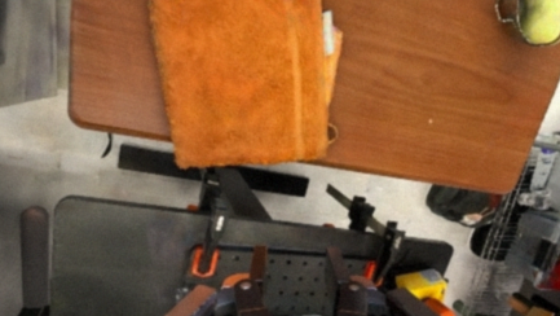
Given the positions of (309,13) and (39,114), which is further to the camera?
(39,114)

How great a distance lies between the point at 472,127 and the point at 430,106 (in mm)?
78

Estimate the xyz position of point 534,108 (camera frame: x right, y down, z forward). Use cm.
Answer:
(35.6, -6.6, 51.0)

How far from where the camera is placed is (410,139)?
0.464m

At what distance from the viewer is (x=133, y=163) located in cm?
103.4

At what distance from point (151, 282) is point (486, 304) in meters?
1.838

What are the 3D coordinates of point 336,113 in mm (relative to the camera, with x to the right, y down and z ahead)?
(67, -49, 427)

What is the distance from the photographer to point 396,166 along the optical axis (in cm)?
46.7

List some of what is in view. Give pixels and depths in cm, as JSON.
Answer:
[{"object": "orange folded towel", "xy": [217, 79], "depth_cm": 37.3}, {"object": "metal bowl", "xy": [510, 26], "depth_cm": 45.2}]

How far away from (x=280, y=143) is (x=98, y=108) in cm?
18.5

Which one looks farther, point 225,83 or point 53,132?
point 53,132

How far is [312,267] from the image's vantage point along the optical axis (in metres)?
0.505

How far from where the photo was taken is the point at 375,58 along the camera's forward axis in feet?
1.398

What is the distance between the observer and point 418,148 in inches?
18.51

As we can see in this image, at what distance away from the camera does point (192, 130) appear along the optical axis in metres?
0.376

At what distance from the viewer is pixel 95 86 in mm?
351

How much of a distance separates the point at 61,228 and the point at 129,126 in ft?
0.520

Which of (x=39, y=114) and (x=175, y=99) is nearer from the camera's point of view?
(x=175, y=99)
